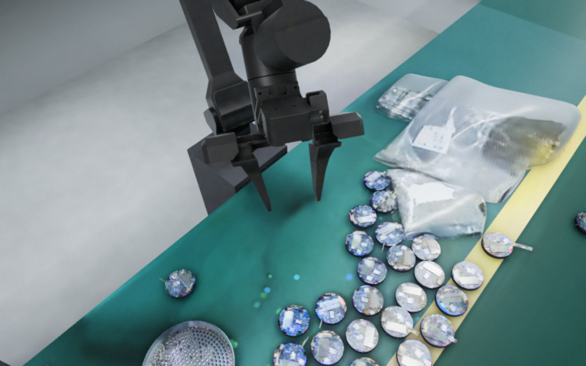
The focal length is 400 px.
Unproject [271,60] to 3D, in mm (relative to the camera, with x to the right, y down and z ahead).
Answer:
(-21, -121, 398)

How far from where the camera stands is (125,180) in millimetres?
1699

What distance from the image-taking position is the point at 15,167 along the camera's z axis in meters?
1.758

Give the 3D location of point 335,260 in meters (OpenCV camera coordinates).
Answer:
(0.067, 0.122, 0.637)

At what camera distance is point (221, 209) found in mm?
703

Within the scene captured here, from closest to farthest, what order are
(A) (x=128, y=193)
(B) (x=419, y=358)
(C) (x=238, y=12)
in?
(C) (x=238, y=12)
(B) (x=419, y=358)
(A) (x=128, y=193)

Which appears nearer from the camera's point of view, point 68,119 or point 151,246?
point 151,246

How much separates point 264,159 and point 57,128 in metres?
1.565

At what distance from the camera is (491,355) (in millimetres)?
549

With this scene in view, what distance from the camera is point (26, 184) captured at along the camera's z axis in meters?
1.698

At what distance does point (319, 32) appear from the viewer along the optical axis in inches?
14.84

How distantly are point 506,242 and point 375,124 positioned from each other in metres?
0.334

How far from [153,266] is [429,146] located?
0.513 meters

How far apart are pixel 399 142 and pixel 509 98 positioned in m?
0.207

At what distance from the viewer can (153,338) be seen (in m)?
0.566

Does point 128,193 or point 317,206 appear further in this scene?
point 128,193

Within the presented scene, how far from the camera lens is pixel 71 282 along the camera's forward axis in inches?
55.62
